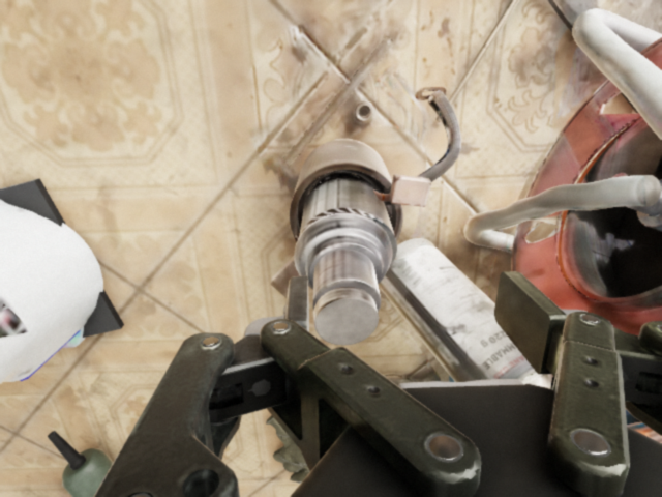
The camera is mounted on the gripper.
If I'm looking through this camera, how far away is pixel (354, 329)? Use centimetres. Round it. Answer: About 19 cm
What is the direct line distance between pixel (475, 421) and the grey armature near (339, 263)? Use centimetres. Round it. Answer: About 13 cm
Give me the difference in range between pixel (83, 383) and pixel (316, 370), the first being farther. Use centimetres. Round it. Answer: About 40 cm
